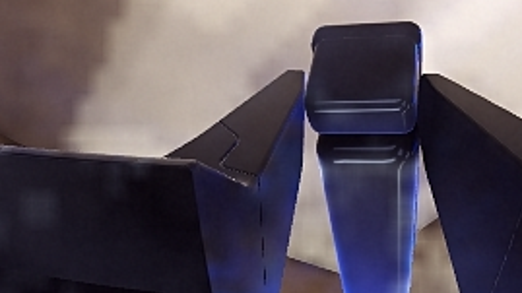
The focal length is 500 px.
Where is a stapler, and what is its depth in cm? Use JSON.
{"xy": [383, 183], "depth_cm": 10.5}
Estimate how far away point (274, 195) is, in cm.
7.0
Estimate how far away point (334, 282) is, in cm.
40.2
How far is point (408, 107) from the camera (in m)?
0.091
